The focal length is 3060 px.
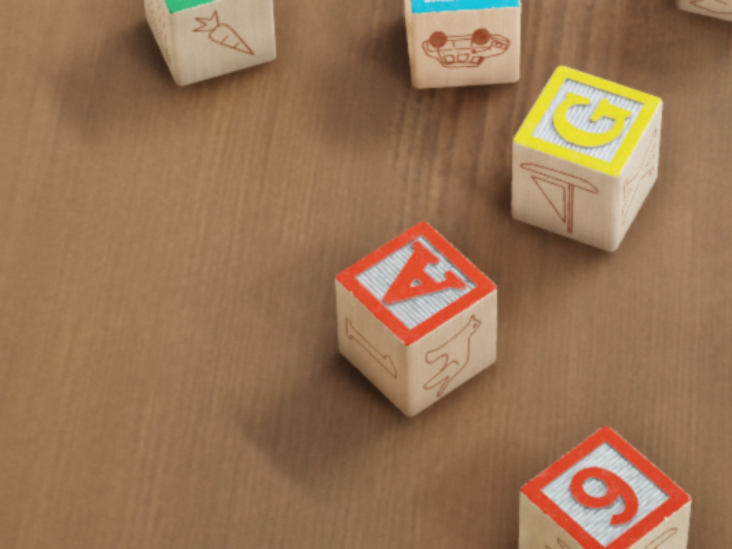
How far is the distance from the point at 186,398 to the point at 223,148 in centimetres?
8.4

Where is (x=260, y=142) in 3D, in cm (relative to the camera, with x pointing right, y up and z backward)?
(-2.8, 3.6, -82.4)

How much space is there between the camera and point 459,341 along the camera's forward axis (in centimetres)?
75.5

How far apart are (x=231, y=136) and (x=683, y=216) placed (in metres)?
0.123

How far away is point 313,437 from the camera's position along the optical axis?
76.1cm

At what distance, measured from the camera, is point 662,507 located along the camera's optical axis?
0.709 metres

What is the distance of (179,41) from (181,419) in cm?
11.5

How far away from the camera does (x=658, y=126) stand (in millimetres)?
794

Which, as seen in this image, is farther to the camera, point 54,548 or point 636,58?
point 636,58

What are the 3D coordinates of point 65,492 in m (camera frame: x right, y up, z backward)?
(-0.074, -0.053, -0.752)

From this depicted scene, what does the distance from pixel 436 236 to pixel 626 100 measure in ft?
0.220

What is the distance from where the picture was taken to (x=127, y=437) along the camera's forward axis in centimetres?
76.2

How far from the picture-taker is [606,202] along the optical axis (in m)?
0.782

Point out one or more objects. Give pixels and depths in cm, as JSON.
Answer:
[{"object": "wooden block", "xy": [572, 131], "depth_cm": 78.3}]

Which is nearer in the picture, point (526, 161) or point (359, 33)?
point (526, 161)

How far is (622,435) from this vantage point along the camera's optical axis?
0.759 meters

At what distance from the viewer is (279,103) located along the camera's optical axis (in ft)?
2.732

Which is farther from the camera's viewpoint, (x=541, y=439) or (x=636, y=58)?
(x=636, y=58)
